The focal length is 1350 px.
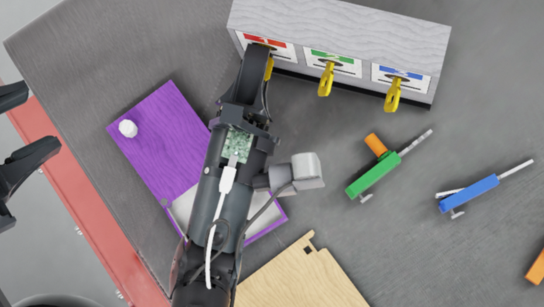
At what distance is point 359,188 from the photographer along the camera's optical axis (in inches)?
57.05

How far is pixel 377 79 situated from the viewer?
1.409 m

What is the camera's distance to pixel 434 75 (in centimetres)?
131.3

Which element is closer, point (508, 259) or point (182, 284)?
point (182, 284)

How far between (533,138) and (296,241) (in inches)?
11.17

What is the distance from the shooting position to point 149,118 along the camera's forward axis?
147.8cm

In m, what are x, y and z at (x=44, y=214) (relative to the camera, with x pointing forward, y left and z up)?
(2.303, 0.389, -0.104)

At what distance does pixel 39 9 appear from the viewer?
7.705 ft

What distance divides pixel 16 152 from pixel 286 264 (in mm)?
353

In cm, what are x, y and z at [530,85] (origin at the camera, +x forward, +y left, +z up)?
(148.5, -28.5, 7.4)

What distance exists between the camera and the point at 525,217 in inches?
57.77

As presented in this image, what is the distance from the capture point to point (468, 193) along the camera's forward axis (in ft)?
4.726

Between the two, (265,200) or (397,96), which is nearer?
(397,96)

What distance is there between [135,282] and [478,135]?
16.22 inches

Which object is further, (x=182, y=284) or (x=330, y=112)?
(x=330, y=112)

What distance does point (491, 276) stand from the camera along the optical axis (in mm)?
1462

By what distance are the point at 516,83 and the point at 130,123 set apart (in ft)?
1.397
